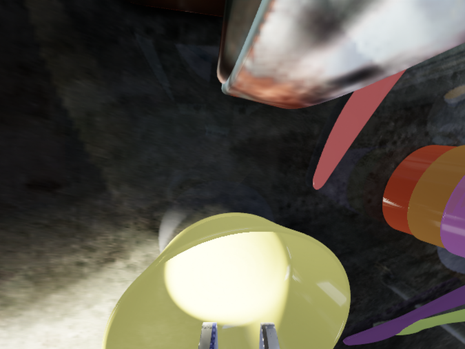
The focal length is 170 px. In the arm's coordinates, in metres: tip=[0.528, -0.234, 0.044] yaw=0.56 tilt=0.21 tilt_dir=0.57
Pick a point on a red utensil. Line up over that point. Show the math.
Red utensil: at (362, 99)
Where the gripper would land: (227, 280)
Gap right in the picture ≈ 0.087 m
Gap up in the picture ≈ 0.125 m
Picture right, in the arm's axes = (cos(yaw), sin(yaw)) = (cos(0.56), sin(0.56)) = (0.847, 0.531)
Picture up, in the arm's axes = (-sin(yaw), cos(yaw)) = (-0.531, 0.847)
Move = gap right × picture right + gap up × picture up = 0.087 × (0.847, 0.531) + 0.125 × (-0.531, 0.847) = (0.007, 0.152) m
New position = tip + move = (0.528, -0.234) + (0.007, 0.152) = (0.535, -0.082) m
Length of the move = √(0.007² + 0.152²) = 0.152 m
Lined up to begin with (within 0.02 m)? 0.152 ≥ 0.02, so no
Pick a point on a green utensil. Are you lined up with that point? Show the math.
Green utensil: at (417, 326)
Where the gripper would land: (227, 280)
Gap right in the picture ≈ 0.231 m
Gap up in the picture ≈ -0.112 m
Picture right, in the arm's axes = (cos(yaw), sin(yaw)) = (cos(0.56), sin(0.56)) = (0.847, 0.531)
Picture up, in the arm's axes = (-sin(yaw), cos(yaw)) = (-0.531, 0.847)
Move = gap right × picture right + gap up × picture up = 0.231 × (0.847, 0.531) + (-0.112) × (-0.531, 0.847) = (0.255, 0.028) m
New position = tip + move = (0.528, -0.234) + (0.255, 0.028) = (0.783, -0.206) m
Length of the move = √(0.255² + 0.028²) = 0.257 m
Lined up (within 0.02 m)? 0.257 ≥ 0.02, so no
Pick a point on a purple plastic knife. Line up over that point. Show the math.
Purple plastic knife: at (452, 300)
Where the gripper would land: (227, 280)
Gap right in the picture ≈ 0.259 m
Gap up in the picture ≈ -0.072 m
Picture right, in the arm's axes = (cos(yaw), sin(yaw)) = (cos(0.56), sin(0.56)) = (0.847, 0.531)
Picture up, in the arm's axes = (-sin(yaw), cos(yaw)) = (-0.531, 0.847)
Move = gap right × picture right + gap up × picture up = 0.259 × (0.847, 0.531) + (-0.072) × (-0.531, 0.847) = (0.258, 0.077) m
New position = tip + move = (0.528, -0.234) + (0.258, 0.077) = (0.786, -0.157) m
Length of the move = √(0.258² + 0.077²) = 0.269 m
Lined up to begin with (within 0.02 m)? 0.269 ≥ 0.02, so no
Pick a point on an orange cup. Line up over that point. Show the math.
Orange cup: at (408, 171)
Where the gripper would land: (227, 280)
Gap right in the picture ≈ 0.137 m
Gap up in the picture ≈ 0.079 m
Picture right, in the arm's axes = (cos(yaw), sin(yaw)) = (cos(0.56), sin(0.56)) = (0.847, 0.531)
Picture up, in the arm's axes = (-sin(yaw), cos(yaw)) = (-0.531, 0.847)
Move = gap right × picture right + gap up × picture up = 0.137 × (0.847, 0.531) + 0.079 × (-0.531, 0.847) = (0.074, 0.140) m
New position = tip + move = (0.528, -0.234) + (0.074, 0.140) = (0.602, -0.094) m
Length of the move = √(0.074² + 0.140²) = 0.158 m
Lined up to begin with (within 0.02 m)? 0.158 ≥ 0.02, so no
